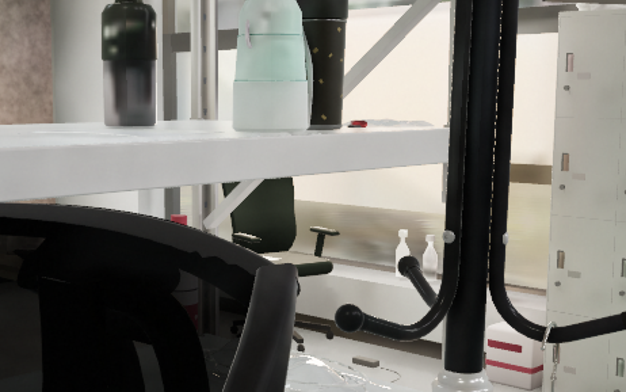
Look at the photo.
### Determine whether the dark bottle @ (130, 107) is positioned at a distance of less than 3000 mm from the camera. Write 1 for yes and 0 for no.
1

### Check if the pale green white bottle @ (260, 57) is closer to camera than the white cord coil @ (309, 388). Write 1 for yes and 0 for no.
1

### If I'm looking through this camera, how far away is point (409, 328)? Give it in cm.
I'd estimate 75.9 cm.

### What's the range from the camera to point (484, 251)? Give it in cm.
About 79.4 cm from the camera.

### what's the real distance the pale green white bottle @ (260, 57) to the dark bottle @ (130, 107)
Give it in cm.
Estimated: 29.0 cm.

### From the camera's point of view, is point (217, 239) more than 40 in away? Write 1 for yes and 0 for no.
0

